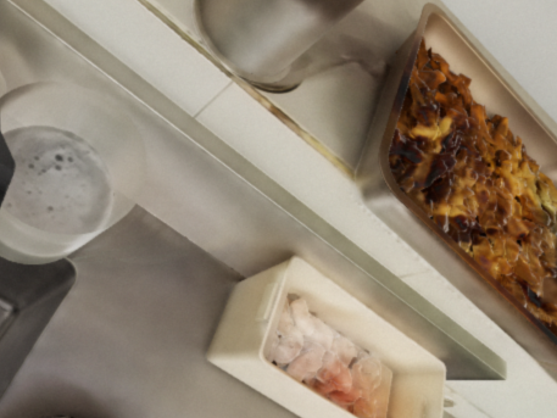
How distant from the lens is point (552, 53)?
0.718 m

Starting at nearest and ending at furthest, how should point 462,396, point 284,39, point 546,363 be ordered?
point 284,39, point 546,363, point 462,396

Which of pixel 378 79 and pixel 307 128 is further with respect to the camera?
pixel 378 79

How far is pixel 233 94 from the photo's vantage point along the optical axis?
1.273 ft

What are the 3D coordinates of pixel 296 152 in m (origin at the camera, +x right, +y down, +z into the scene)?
(0.015, -0.054, 0.425)

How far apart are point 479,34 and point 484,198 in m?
0.355

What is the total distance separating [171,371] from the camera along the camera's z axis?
1.671ft

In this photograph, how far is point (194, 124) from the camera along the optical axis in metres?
0.421

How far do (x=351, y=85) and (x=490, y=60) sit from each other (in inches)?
14.73

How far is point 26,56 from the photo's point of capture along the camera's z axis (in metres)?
0.386

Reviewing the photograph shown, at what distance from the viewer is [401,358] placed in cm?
63.0

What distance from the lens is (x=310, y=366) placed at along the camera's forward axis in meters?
0.530

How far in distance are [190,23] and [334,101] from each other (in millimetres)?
162

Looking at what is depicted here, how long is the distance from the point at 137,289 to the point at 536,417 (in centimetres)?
61.4

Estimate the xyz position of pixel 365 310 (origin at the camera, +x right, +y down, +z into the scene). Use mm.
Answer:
(99, 118, 558)

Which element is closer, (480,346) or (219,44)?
(219,44)

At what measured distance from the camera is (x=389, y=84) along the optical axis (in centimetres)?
49.8

